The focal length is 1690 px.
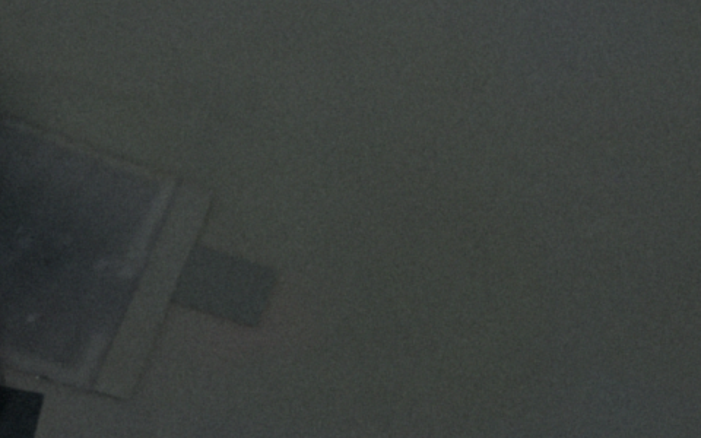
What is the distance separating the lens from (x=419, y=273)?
45.68 inches

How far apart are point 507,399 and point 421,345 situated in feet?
0.221

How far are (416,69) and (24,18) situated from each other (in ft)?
0.979

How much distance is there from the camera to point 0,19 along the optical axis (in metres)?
1.244

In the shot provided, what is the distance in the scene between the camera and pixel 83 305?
3.554ft

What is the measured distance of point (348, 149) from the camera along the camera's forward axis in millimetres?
1226

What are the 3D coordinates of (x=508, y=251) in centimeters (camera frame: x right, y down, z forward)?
(11.2, 2.3, 119.0)

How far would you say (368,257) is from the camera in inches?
45.70

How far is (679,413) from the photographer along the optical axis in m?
1.123

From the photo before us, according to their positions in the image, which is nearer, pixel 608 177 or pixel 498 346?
pixel 498 346

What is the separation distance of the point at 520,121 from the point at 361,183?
5.94 inches

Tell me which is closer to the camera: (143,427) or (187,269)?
(143,427)

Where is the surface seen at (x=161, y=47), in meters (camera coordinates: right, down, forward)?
(-0.141, -0.128, 1.258)

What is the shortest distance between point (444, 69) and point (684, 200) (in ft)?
0.686

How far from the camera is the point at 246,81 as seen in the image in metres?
1.252

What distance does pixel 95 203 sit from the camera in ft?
3.747
